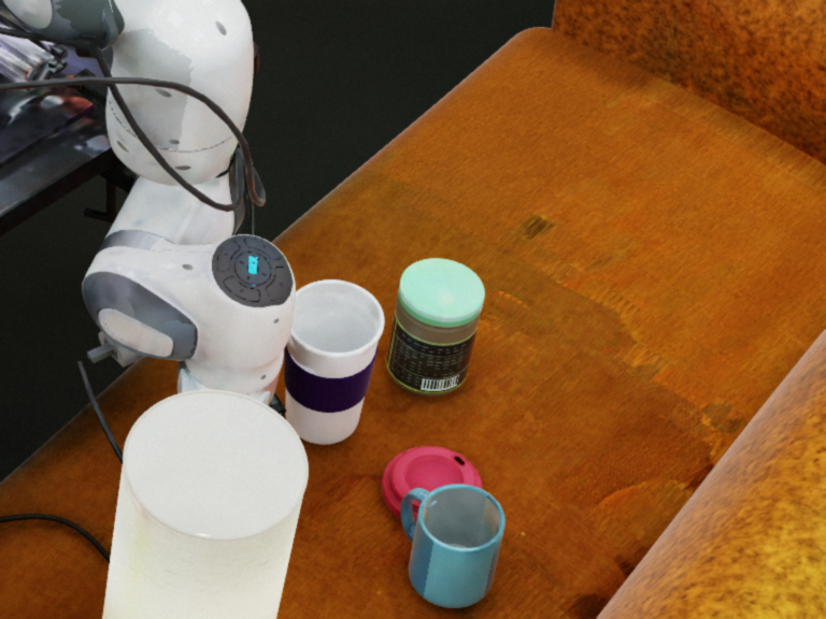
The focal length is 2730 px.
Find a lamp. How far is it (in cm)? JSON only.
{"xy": [187, 507], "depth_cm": 225.6}
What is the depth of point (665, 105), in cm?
301.1
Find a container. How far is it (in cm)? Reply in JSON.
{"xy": [414, 349], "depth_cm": 263.4}
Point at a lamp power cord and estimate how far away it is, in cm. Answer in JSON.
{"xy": [16, 517], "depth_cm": 252.3}
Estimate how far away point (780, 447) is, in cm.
215.9
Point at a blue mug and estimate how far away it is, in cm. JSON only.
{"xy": [449, 547], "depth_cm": 242.6}
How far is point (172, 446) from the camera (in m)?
2.181
